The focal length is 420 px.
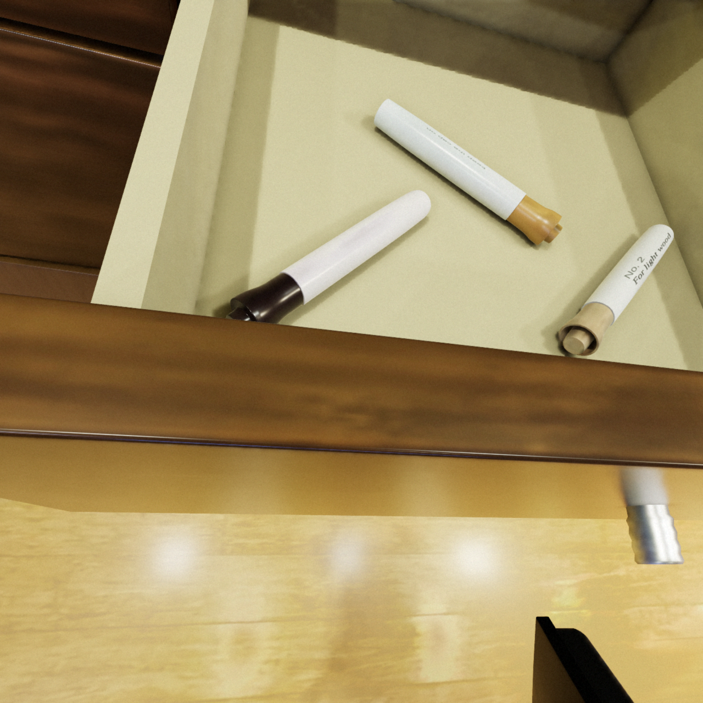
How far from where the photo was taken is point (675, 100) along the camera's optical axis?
0.922ft

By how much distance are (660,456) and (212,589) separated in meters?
1.087

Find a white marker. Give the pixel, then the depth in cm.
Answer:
(429,147), 22.9 cm

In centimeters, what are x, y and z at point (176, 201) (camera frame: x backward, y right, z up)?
(-11.7, -4.9, 4.2)

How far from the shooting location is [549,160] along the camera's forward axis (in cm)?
27.3

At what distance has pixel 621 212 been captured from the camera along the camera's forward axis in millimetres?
269

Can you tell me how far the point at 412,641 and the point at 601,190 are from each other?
1078 millimetres

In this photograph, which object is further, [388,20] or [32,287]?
[32,287]

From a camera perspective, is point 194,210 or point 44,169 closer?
point 194,210

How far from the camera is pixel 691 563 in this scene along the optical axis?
126.5 centimetres

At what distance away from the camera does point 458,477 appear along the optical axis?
0.231ft

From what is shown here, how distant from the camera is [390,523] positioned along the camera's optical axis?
3.604 feet

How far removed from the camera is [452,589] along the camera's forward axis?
1.070 m

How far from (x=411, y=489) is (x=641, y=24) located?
410 mm

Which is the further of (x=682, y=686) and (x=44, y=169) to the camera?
(x=682, y=686)

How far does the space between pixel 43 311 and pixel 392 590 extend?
1.159 meters

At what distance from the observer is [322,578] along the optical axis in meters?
1.008

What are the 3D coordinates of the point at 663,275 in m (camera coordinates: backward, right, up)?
(-0.254, 0.188, 0.046)
